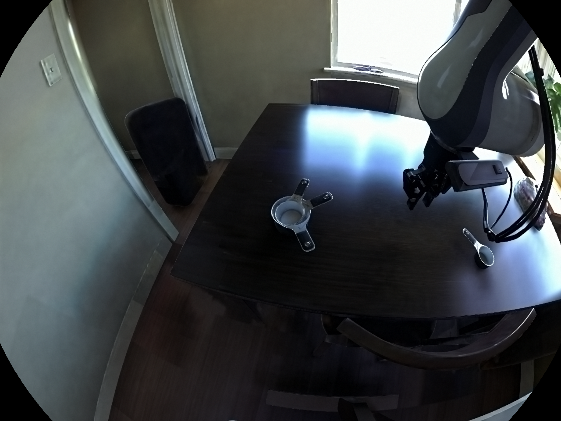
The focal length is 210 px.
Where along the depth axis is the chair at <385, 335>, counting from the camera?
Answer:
545 mm.
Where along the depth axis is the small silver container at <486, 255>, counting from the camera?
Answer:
369 mm.
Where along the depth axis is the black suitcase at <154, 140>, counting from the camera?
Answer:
1111 mm.
